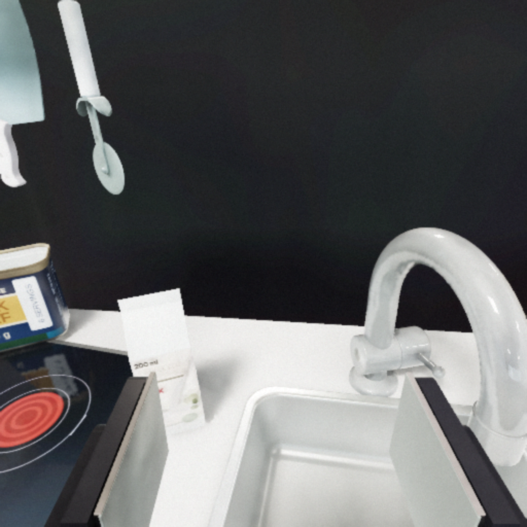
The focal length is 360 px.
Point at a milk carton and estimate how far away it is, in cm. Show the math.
Pixel: (154, 350)
Opposite edges: (131, 370), (193, 357)
Apparent size = √((193 − 131)² + (370 − 357)²) = 63 px
Physical size ≈ 3.8 cm
Distance = focal length × physical size ÷ apparent size = 360 × 3.8 ÷ 63 = 21.7 cm
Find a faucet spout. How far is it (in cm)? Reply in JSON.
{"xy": [486, 289], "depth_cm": 15.9}
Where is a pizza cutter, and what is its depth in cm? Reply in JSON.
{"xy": [111, 180], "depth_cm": 29.5}
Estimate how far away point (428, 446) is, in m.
0.09
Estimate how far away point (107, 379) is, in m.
0.31
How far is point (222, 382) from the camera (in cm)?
30.4
